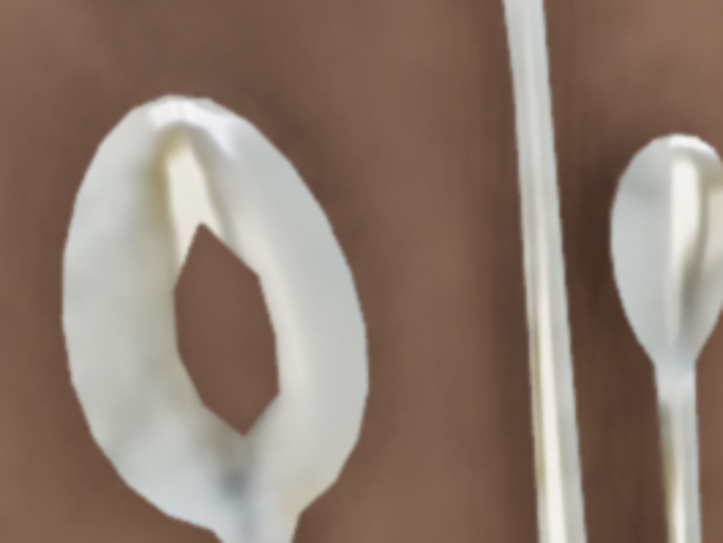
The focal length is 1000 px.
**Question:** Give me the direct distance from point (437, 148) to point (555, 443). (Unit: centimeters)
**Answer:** 3.3

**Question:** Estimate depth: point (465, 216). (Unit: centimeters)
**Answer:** 10.4

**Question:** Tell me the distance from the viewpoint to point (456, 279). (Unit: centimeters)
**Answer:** 10.5

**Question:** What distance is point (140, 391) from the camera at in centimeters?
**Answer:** 10.4

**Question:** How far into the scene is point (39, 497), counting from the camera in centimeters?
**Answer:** 10.7

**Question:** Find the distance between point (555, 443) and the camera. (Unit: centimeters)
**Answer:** 10.3

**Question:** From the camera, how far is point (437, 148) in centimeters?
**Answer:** 10.3

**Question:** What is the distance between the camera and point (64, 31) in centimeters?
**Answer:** 9.9

